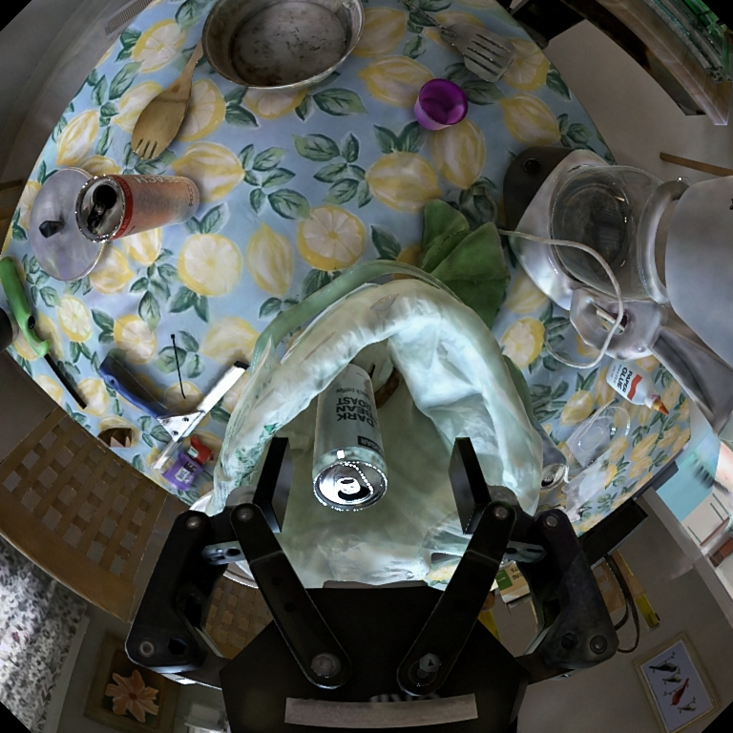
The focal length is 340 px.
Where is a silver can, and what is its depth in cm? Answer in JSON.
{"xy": [360, 460], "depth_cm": 22.6}
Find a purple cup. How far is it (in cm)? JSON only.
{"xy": [439, 109], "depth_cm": 29.9}
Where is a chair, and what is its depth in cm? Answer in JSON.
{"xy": [71, 566], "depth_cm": 43.0}
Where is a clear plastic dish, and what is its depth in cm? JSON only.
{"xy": [609, 423], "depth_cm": 52.6}
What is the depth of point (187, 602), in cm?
8.6
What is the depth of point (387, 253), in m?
0.375
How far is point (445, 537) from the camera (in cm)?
25.5
